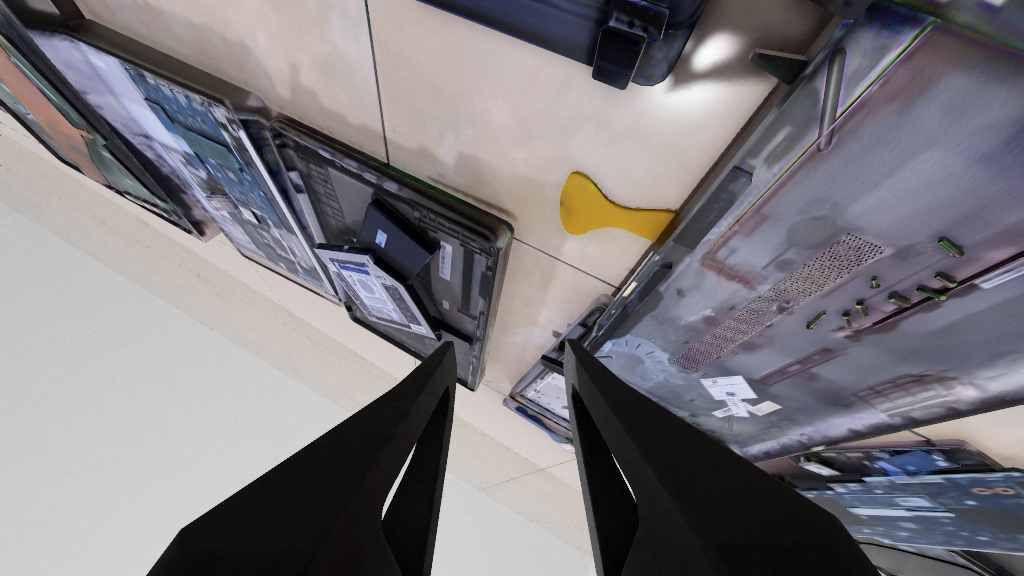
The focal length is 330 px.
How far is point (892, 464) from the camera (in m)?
0.281
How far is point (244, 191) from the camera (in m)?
0.393
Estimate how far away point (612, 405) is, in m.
0.067
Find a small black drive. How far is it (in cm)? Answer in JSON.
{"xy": [378, 227], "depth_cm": 30.5}
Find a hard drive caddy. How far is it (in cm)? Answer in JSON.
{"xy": [373, 284], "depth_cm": 37.4}
